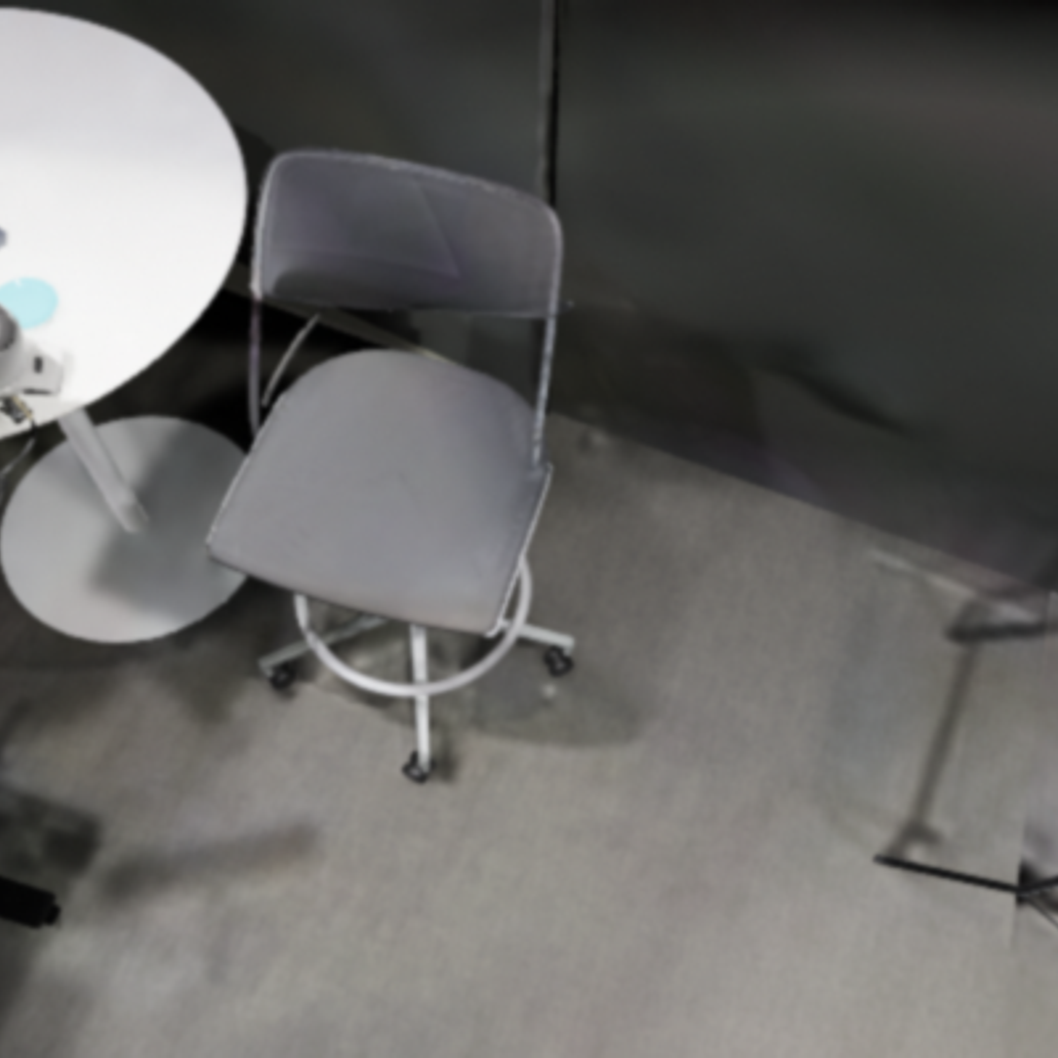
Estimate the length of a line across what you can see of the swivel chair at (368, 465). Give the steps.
True size ≈ 52.5 cm
Endpoints: (243, 465), (552, 465)
Apparent size = 552 - 243 = 309 px
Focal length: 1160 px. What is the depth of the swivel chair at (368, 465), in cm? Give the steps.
Depth = focal length · true size / apparent size = 1160 · 52.5 / 309 = 197.1 cm
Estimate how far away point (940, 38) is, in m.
1.77
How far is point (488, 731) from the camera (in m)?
2.61
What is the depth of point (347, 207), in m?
1.82
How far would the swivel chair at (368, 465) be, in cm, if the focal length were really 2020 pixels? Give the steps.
Depth = focal length · true size / apparent size = 2020 · 52.5 / 309 = 343.2 cm
